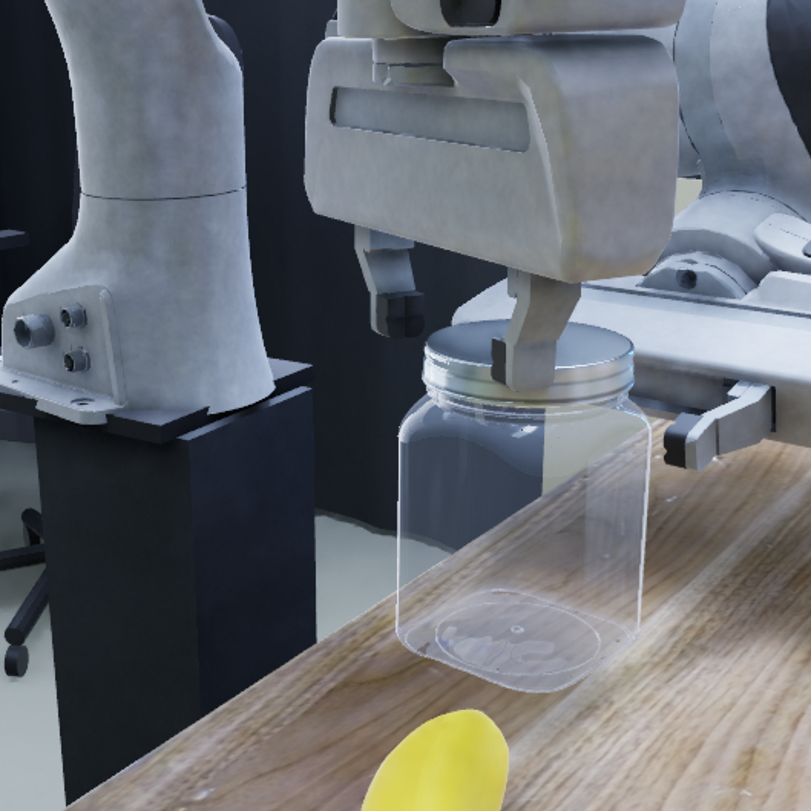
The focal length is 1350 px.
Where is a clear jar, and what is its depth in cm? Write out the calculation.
Pixel: (569, 566)
Edges: (518, 689), (526, 408)
Apparent span = √((526 − 518)² + (689 − 408)²) = 281 px
Physical span ≈ 11.2 cm
Distance from the camera = focal length × physical span / apparent span = 1350 × 11.2 / 281 = 53.8 cm
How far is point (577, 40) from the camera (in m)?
0.418
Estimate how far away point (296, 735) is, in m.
0.507
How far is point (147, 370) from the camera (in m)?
0.874
